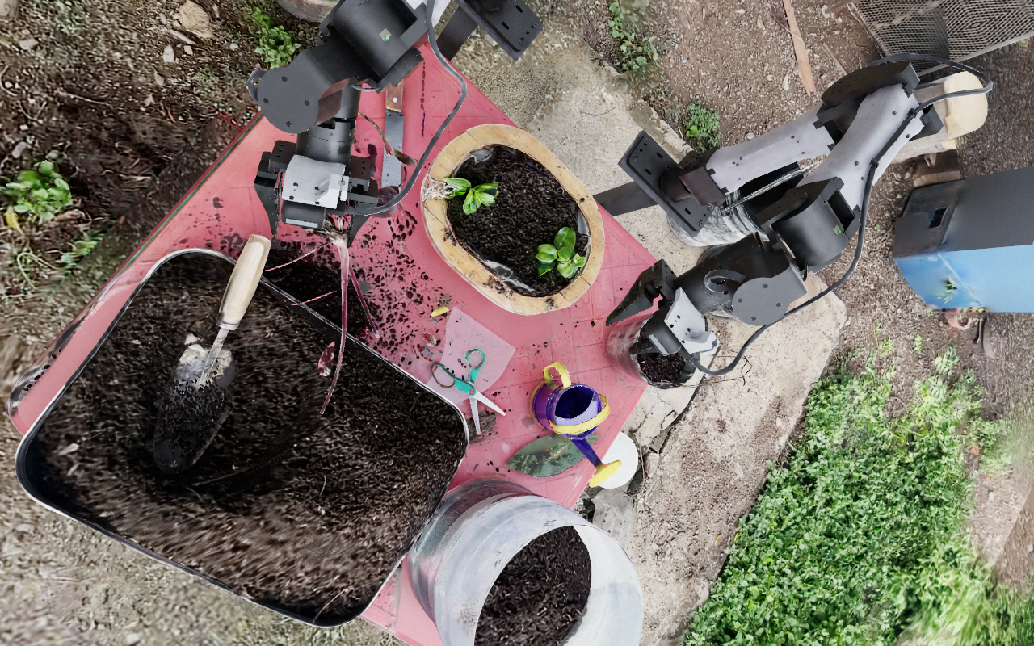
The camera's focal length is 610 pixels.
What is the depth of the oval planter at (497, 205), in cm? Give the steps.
Actual span ≈ 30.8 cm
Endpoints: (441, 149), (584, 293)
Span in the image = √((584 - 441)² + (293 - 149)²) = 203 px
Distance = focal length × actual span / span in the image = 610 × 30.8 / 203 = 92.6 cm
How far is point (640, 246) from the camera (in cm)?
112.6
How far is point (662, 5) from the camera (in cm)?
206.1
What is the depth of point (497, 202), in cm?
92.3
